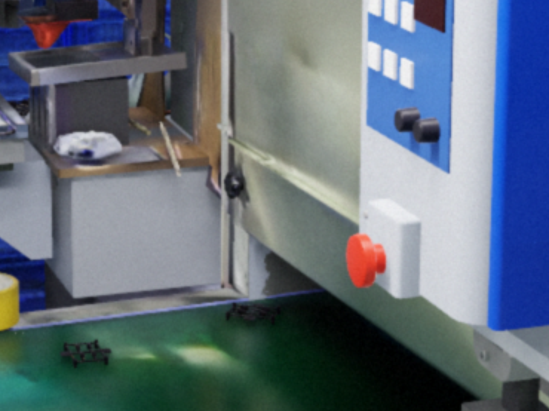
distance camera the crumpled white rag at pixel 79,149
Answer in centimetres. Leave out the unit. Answer: 297
distance camera the spot at 327,325
Answer in centimetres. Leave out the unit. Answer: 284
distance camera the spot at 506,80
Answer in centimetres. Leave out the unit. Answer: 144
distance camera the spot at 33,18
Answer in centimetres. Leave out the unit. Answer: 298
distance camera the spot at 183,224
Answer in centimetres. Leave out the unit. Answer: 305
distance camera the spot at 110,266
Answer in centimetres. Leave out the unit. Answer: 303
